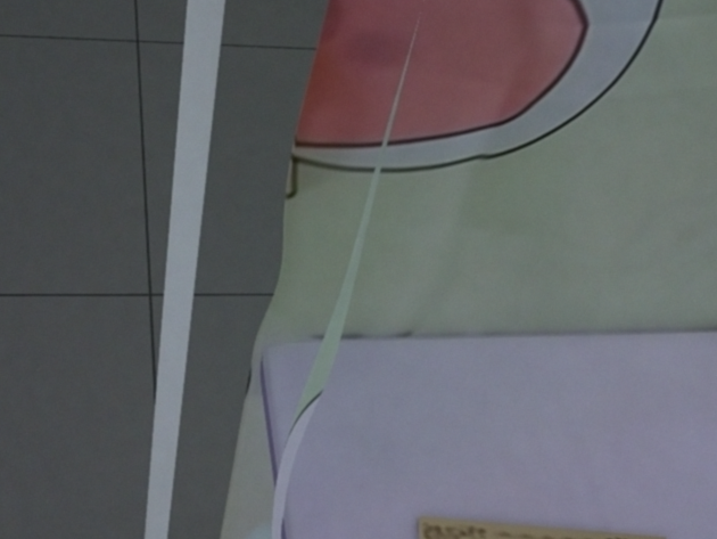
Prompt: Taking depth into account, what's the distance between pixel (138, 34) and pixel (138, 46)?
A: 0.02 m
B: 0.03 m
Response: B

Prompt: I need the actual distance from pixel (148, 237) to pixel (137, 14), not the on-screen one.
A: 0.26 m
B: 0.56 m
Response: B

Prompt: Is pixel (138, 46) or is pixel (264, 390) the farther one from the camera?
A: pixel (138, 46)
B: pixel (264, 390)
Response: A

Prompt: Hey, which is nearer the camera, pixel (472, 528) or pixel (148, 237)?
A: pixel (472, 528)
B: pixel (148, 237)
Response: A

Prompt: Give the depth of pixel (138, 34) relative to the camera.
A: 4.32 m
B: 8.22 m
C: 2.27 m
D: 1.19 m
Response: C

Prompt: Find the real distance, not the image one, between pixel (141, 125) and pixel (472, 528).
A: 1.42 m
B: 0.30 m
C: 0.14 m
D: 0.66 m
Response: A

Prompt: Where along the depth axis is pixel (137, 14), counting from the camera?
A: 1.22 m
B: 2.31 m
C: 4.38 m
D: 8.29 m
Response: B

Prompt: For this image, is pixel (141, 125) less than 5 m away from the camera?
A: No
B: Yes
Response: B

